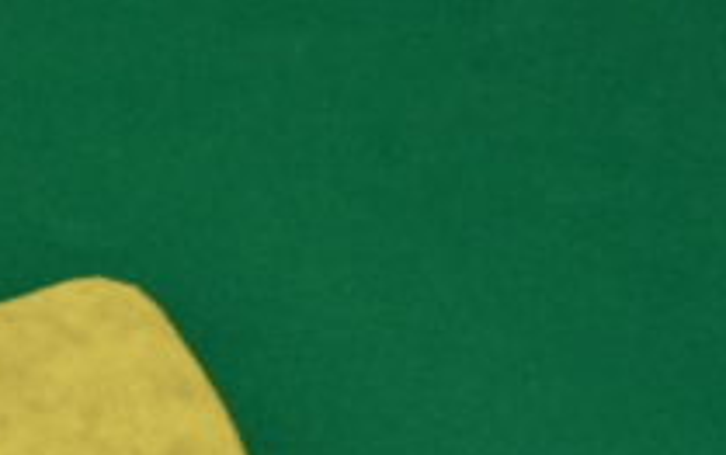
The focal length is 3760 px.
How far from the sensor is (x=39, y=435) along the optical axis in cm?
31.8

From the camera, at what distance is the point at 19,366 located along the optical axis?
32.1 centimetres

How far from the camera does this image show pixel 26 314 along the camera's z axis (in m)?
0.326

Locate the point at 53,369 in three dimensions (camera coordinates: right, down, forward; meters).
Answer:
(-0.027, 0.012, 0.323)

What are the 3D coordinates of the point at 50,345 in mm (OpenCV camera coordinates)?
(-27, 10, 324)

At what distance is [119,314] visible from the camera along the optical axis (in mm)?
327

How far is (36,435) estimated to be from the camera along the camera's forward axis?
0.318 metres

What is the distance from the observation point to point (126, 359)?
1.064ft

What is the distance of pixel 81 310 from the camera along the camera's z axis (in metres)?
0.327

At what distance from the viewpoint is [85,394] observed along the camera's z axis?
1.055 ft

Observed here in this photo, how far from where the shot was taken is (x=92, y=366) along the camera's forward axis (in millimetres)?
324

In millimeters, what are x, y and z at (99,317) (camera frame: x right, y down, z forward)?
(-23, 8, 327)
